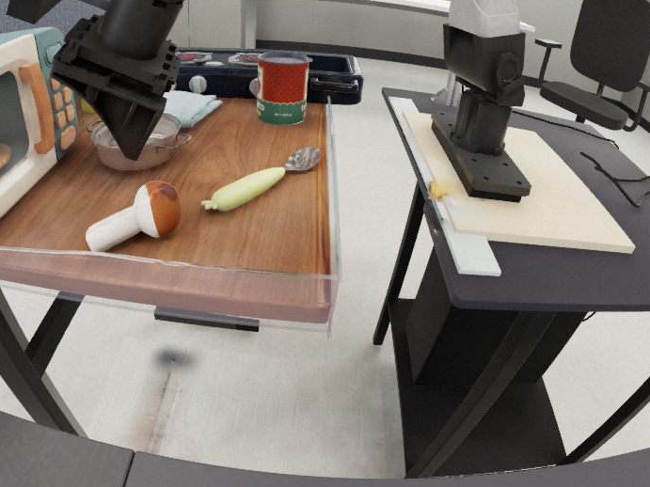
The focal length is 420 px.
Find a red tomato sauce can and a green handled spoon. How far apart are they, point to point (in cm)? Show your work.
Red tomato sauce can: at (291, 77), depth ≈ 49.3 cm
Green handled spoon: at (242, 187), depth ≈ 37.3 cm
Offset across the image ≈ 15.6 cm
Depth offset = 49.3 - 37.3 = 12.0 cm
Straight-line distance = √(offset across the image² + depth offset²) = √(15.6² + 12.0²) = 19.7 cm
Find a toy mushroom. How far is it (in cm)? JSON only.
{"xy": [152, 202], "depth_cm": 30.7}
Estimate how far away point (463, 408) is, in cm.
46.5
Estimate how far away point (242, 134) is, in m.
0.503
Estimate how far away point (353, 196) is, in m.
1.693
